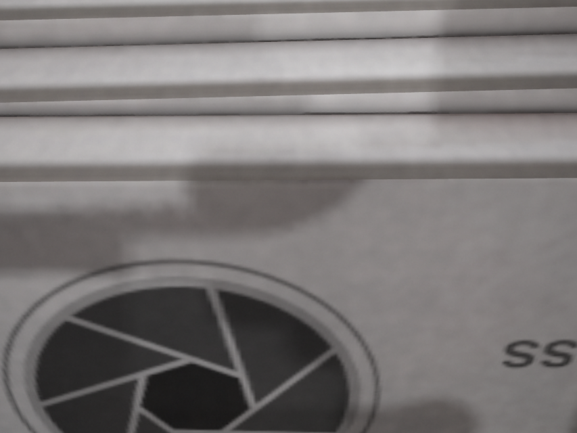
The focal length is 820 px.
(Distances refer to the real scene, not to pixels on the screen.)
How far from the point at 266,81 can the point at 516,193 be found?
2.2 centimetres

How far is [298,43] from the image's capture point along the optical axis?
0.07 metres

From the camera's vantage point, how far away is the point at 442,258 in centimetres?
6.7

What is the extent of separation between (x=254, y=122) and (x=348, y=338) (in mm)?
22

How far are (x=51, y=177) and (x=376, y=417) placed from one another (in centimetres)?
4.2

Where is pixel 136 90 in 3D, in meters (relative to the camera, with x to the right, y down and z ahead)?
(-0.012, -0.010, 0.067)

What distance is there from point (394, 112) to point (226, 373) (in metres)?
0.03

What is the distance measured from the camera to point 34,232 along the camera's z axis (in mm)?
65

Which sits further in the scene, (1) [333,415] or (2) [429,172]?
(1) [333,415]

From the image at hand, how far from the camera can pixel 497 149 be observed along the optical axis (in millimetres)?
63

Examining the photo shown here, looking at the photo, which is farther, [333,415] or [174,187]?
[333,415]

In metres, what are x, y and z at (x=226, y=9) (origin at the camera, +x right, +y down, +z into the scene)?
(-0.005, -0.018, 0.071)

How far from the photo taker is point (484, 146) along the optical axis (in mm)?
64

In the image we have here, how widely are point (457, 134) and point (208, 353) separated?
0.100ft

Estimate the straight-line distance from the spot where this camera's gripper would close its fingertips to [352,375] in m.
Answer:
0.03

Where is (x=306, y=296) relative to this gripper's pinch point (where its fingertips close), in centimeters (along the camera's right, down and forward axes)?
(-1.1, -1.1, -3.3)

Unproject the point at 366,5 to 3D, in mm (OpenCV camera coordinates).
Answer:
(7, -18, 71)

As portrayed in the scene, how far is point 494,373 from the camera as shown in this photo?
3.10 inches

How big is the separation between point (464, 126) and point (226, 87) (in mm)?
19

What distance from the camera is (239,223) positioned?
0.211ft

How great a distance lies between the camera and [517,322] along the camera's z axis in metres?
0.07

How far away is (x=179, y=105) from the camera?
2.62 inches

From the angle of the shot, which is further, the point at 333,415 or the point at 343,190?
the point at 333,415
